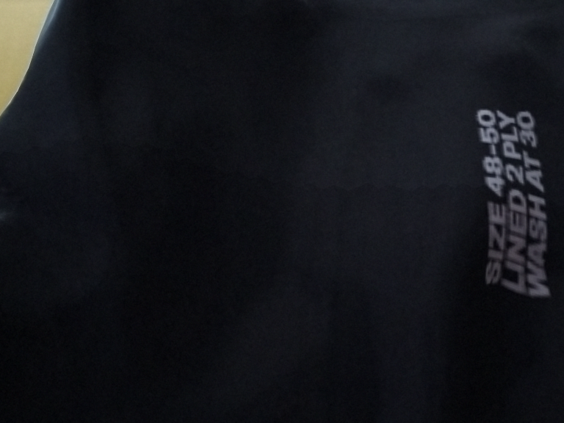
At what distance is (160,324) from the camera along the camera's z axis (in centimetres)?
15.6

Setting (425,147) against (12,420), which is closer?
(12,420)

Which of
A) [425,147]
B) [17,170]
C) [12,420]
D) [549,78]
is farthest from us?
[549,78]

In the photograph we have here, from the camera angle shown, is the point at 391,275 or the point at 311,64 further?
the point at 311,64

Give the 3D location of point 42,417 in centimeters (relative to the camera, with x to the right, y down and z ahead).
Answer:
(-4.7, 4.0, 14.2)

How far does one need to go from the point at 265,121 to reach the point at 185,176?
1.18 inches

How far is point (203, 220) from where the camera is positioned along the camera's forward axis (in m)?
0.171

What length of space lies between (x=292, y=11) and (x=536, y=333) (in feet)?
0.361

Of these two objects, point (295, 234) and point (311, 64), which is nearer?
point (295, 234)

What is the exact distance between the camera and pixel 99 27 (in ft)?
0.593

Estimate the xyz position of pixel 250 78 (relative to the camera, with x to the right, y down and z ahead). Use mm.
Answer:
(-8, -35, 194)

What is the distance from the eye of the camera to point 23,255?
0.516 ft

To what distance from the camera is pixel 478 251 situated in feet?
0.592

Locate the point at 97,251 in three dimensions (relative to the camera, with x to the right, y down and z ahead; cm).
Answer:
(-4.0, 0.9, 15.7)

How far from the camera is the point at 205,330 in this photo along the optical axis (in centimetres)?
16.1

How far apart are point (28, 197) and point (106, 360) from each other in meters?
0.043

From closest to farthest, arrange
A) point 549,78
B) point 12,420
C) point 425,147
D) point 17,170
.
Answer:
1. point 12,420
2. point 17,170
3. point 425,147
4. point 549,78

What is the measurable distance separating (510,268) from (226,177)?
0.250 ft

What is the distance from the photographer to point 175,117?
0.177 metres

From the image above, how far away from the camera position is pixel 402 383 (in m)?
0.164

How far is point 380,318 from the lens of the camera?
0.170 m

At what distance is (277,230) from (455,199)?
0.154 ft

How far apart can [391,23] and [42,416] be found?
14.8cm
